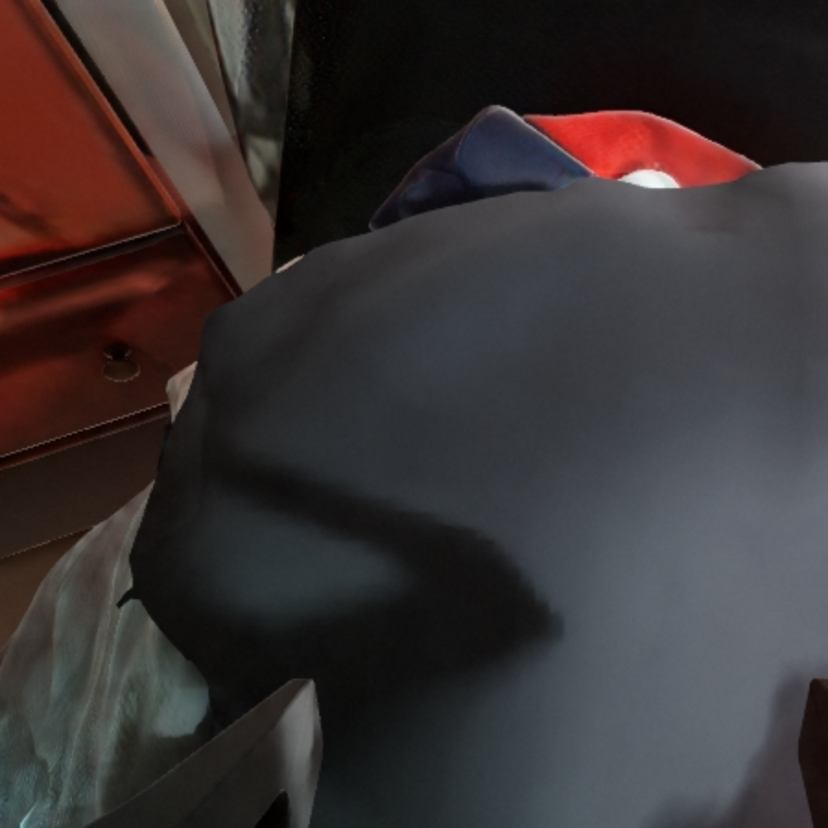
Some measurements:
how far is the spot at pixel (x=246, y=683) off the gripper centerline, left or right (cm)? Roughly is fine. left by 8 cm
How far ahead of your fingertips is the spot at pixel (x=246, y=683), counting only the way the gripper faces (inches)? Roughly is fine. 3 in
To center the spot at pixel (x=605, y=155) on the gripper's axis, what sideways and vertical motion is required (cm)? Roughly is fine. right by 3 cm, up by 4 cm
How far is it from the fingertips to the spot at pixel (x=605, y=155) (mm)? 402 mm
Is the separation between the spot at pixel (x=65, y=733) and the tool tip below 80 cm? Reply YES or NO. YES
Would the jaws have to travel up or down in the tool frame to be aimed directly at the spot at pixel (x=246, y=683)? down
